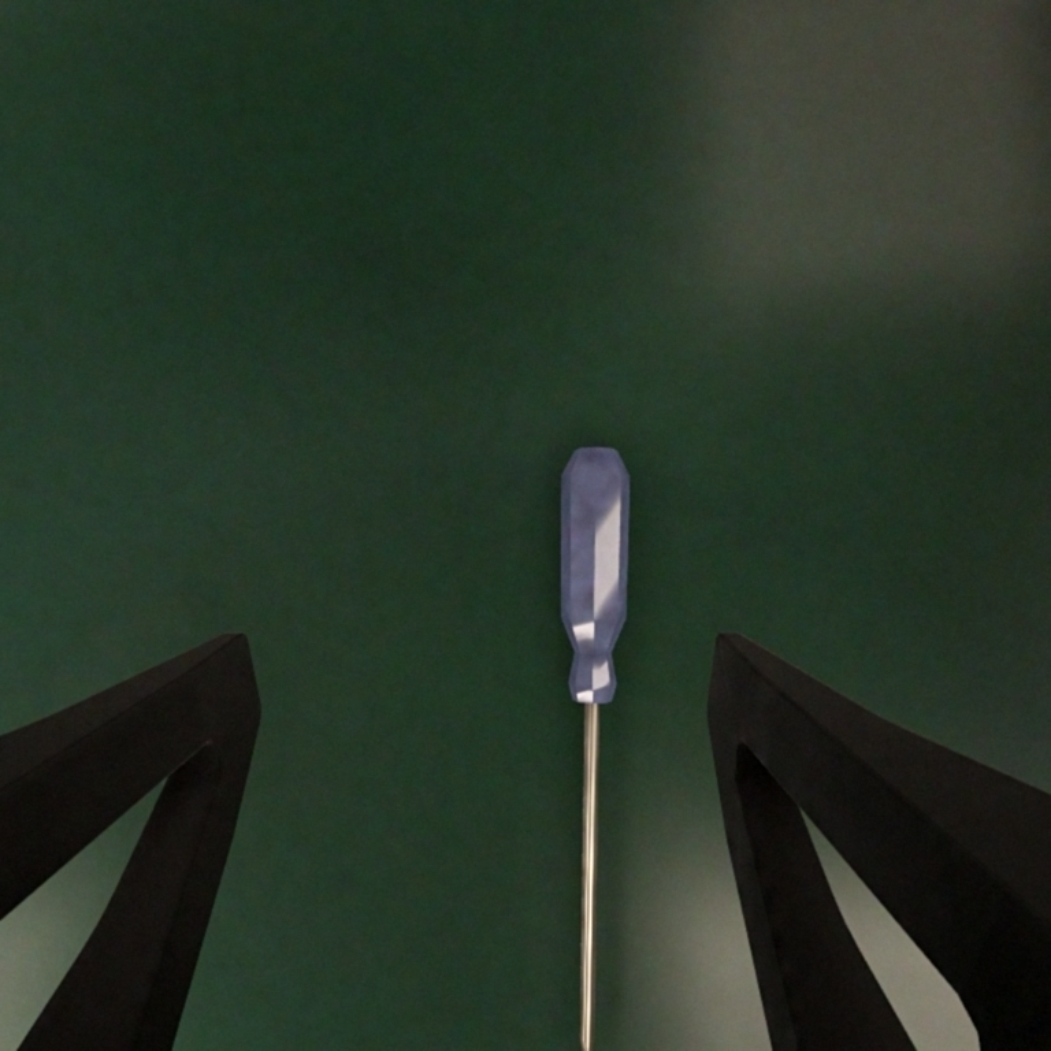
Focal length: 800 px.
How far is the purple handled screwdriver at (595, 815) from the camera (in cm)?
17.9
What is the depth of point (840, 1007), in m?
0.080
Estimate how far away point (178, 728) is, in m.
0.085
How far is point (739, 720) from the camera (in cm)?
9.4
